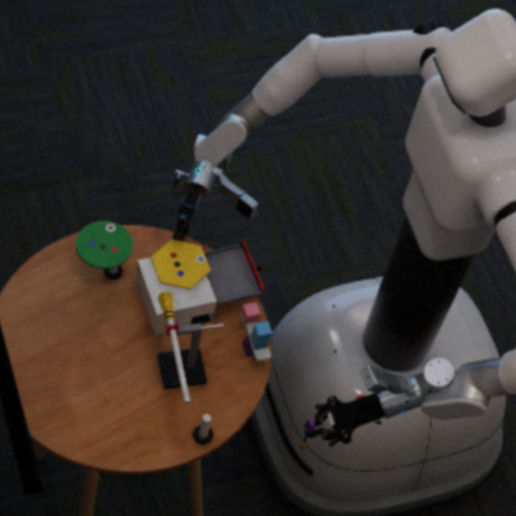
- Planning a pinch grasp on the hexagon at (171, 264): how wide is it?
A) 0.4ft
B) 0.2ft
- A)
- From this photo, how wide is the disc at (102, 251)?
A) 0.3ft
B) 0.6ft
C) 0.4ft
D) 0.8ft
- C)
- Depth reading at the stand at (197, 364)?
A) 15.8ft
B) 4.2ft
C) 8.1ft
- C)
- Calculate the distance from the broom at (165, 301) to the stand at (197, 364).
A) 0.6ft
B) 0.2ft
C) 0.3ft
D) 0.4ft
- A)
